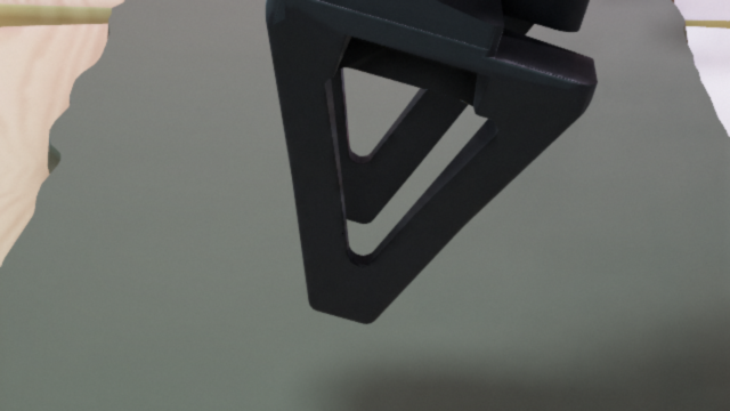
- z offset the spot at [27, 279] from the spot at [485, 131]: 200 millimetres
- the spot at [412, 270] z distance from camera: 452 millimetres
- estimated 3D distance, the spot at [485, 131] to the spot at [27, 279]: 239 millimetres
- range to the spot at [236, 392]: 571 millimetres
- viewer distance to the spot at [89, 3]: 930 millimetres
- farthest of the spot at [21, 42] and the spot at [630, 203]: The spot at [21, 42]
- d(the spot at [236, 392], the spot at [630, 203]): 182 millimetres
